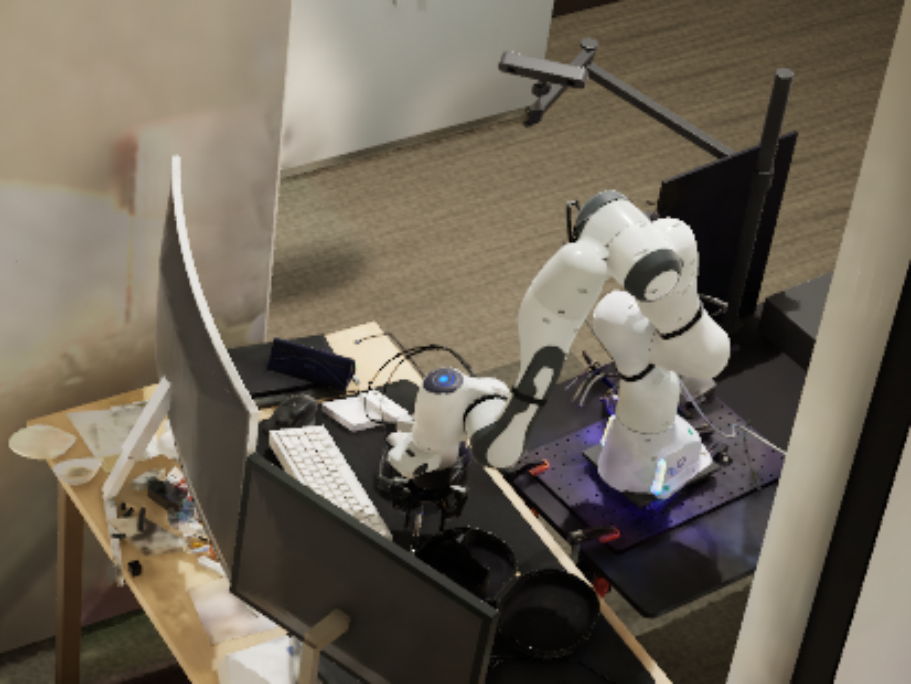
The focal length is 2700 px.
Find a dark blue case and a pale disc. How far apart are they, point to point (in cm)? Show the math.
Dark blue case: at (312, 369), depth ≈ 522.2 cm
Pale disc: at (34, 440), depth ≈ 509.4 cm
Offset in the image plane ≈ 54.3 cm
Depth offset = 522.2 - 509.4 = 12.8 cm
Distance = √(offset in the image plane² + depth offset²) = √(54.3² + 12.8²) = 55.8 cm
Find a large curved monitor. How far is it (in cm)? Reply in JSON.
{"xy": [201, 422], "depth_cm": 463.3}
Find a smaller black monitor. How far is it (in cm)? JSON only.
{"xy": [351, 610], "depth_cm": 442.8}
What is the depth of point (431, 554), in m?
4.906
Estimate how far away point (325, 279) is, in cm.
672.7
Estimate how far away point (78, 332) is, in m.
5.223
